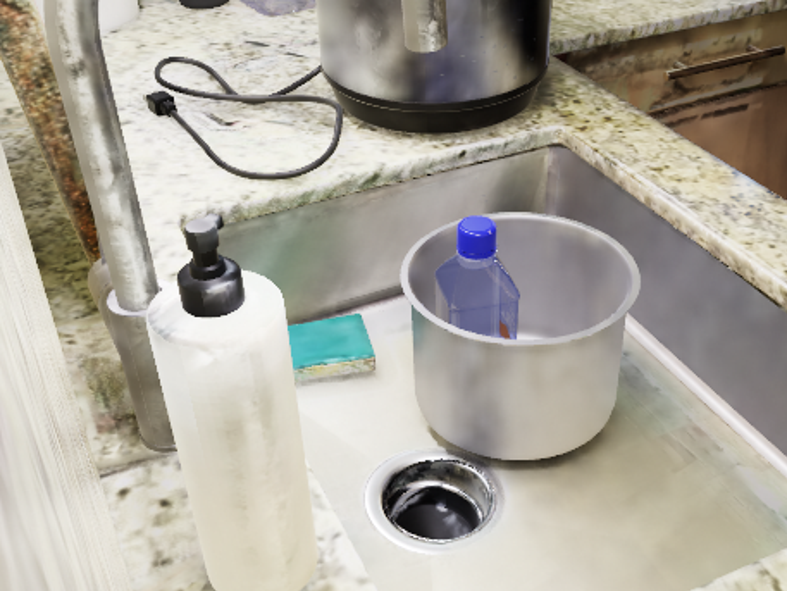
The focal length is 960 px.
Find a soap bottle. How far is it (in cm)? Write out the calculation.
Location: (245, 507)
Edge pixels: (177, 450), (301, 431)
Apparent size = √((301 − 177)² + (450 − 431)²) = 125 px
Physical size ≈ 5.8 cm
Depth = focal length × physical size ÷ apparent size = 960 × 5.8 ÷ 125 = 44.5 cm
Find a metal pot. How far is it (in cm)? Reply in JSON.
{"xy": [567, 347], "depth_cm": 72.9}
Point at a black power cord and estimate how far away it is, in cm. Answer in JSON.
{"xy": [164, 102], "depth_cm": 99.4}
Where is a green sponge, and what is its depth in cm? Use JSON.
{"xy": [336, 348], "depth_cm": 89.9}
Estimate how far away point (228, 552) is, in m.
0.48
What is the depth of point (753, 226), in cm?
81.1
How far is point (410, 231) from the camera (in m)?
0.97
